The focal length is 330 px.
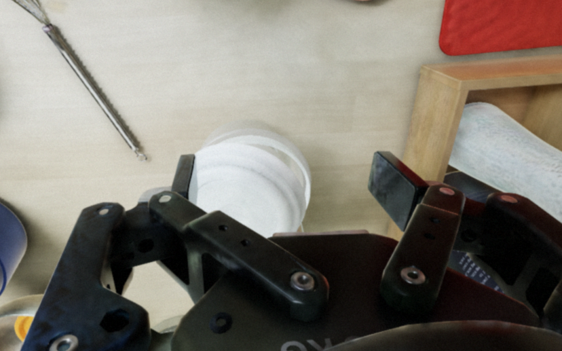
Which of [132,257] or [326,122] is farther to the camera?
[326,122]

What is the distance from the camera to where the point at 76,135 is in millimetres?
262

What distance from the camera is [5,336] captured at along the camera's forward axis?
13.48 inches

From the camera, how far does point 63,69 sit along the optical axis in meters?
0.235

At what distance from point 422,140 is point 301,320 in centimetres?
25.2

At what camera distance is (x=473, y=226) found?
126mm

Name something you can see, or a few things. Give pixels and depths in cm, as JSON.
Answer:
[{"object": "blue cup", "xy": [10, 233], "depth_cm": 26.9}]

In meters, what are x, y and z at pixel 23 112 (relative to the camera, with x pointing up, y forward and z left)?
(0.052, 0.245, 0.212)

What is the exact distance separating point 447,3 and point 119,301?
291 mm

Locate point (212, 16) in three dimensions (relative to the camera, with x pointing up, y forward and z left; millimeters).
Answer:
(118, 237, 52)

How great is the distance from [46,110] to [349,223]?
0.301m

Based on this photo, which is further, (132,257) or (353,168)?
(353,168)

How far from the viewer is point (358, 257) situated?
96mm

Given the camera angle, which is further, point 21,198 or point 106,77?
point 21,198

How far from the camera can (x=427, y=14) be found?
26.5cm

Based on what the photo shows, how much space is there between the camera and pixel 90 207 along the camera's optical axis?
10.1 centimetres

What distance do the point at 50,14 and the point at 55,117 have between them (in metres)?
0.079

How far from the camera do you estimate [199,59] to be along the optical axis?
250 millimetres
